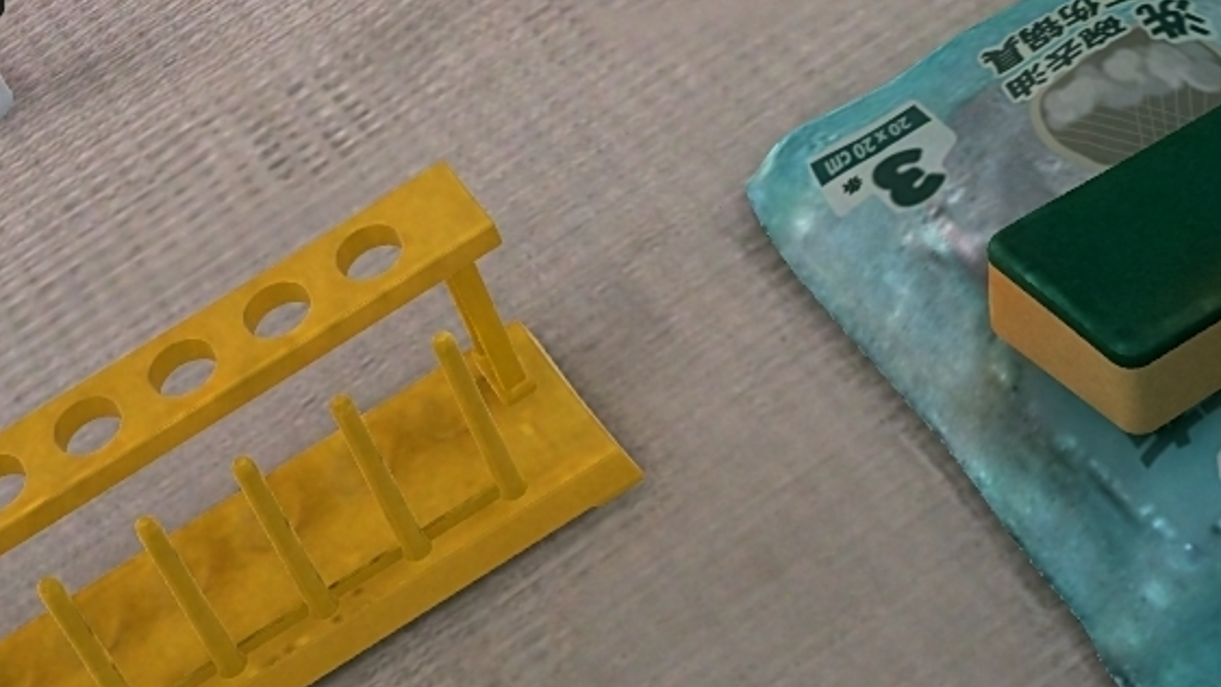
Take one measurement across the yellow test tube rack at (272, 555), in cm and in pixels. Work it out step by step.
Real size ≈ 11.0 cm
Edge pixels: (108, 365), (309, 684)
Size in pixels = √((309 − 108)² + (684 − 365)²) = 377 px
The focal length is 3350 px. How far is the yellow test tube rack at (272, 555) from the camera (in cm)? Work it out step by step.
Depth = focal length × real size ÷ size in pixels = 3350 × 11.0 ÷ 377 = 97.7 cm
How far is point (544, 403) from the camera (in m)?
1.003
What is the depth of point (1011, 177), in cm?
98.6
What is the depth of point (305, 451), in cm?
102.3
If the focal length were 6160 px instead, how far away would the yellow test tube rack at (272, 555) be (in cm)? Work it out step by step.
Depth = focal length × real size ÷ size in pixels = 6160 × 11.0 ÷ 377 = 179.7 cm
